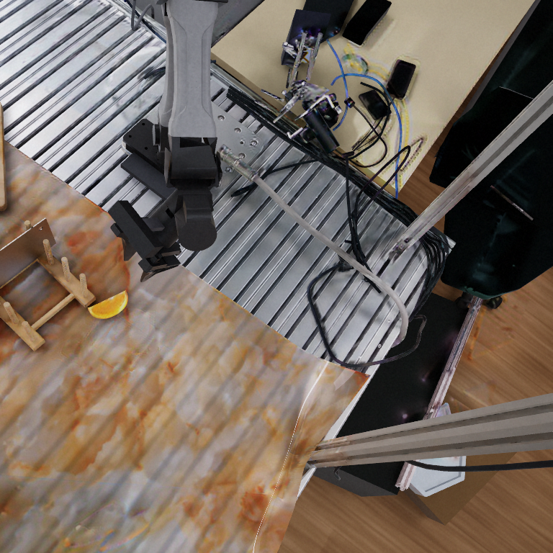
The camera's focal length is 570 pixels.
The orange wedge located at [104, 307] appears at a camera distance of 1.0 m.
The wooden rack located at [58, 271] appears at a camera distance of 1.0 m.
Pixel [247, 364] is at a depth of 1.1 m.
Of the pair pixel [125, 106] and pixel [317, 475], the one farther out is pixel [317, 475].
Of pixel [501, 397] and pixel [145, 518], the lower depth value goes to pixel [145, 518].
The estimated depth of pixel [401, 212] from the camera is 1.3 m.
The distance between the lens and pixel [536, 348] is 2.1 m.
